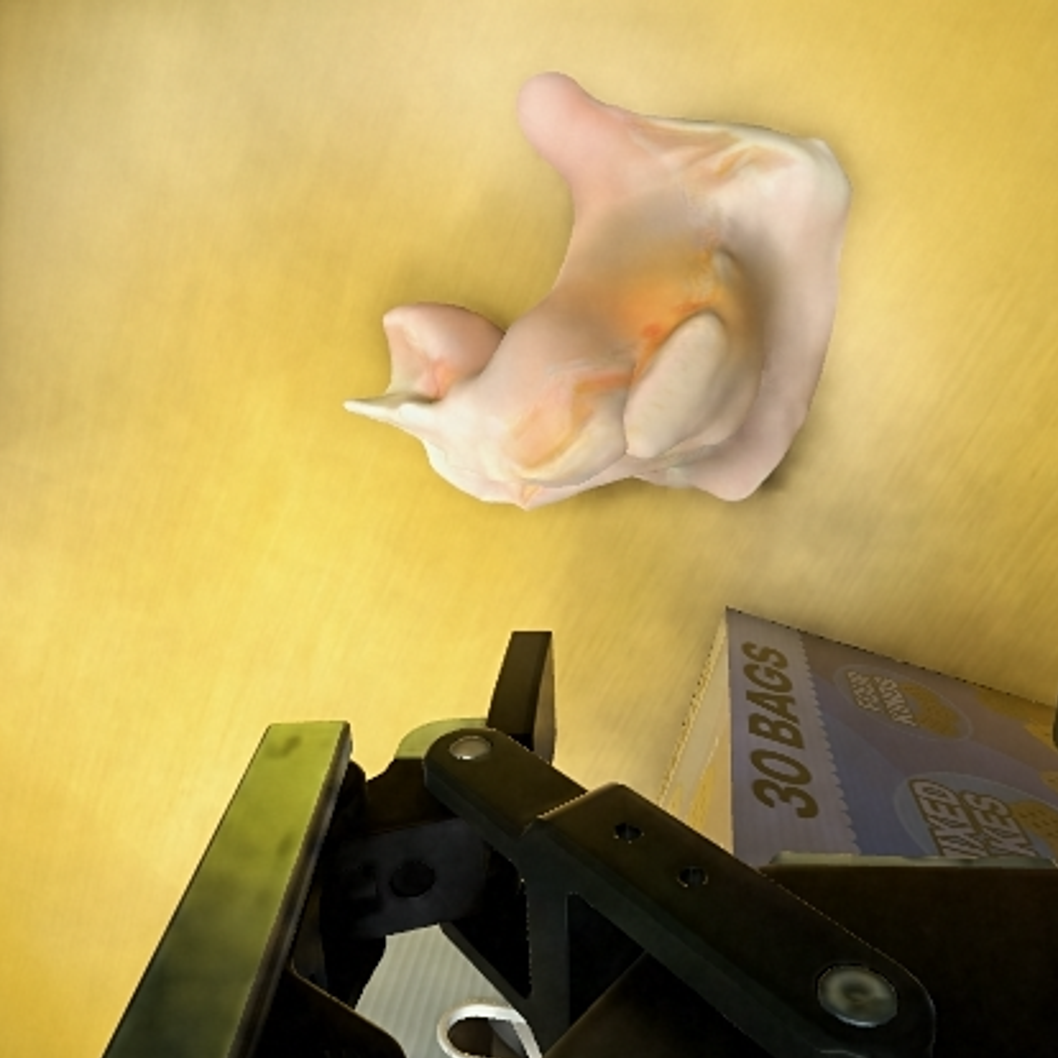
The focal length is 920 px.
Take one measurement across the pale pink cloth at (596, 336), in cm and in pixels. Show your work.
Actual size ≈ 17.2 cm
Opposite edges: (555, 500), (652, 115)
Size in pixels = sqrt((652 - 555)^2 + (500 - 115)^2) = 397 px
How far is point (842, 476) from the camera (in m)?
0.458
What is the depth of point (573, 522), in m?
0.475
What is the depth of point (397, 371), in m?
0.429
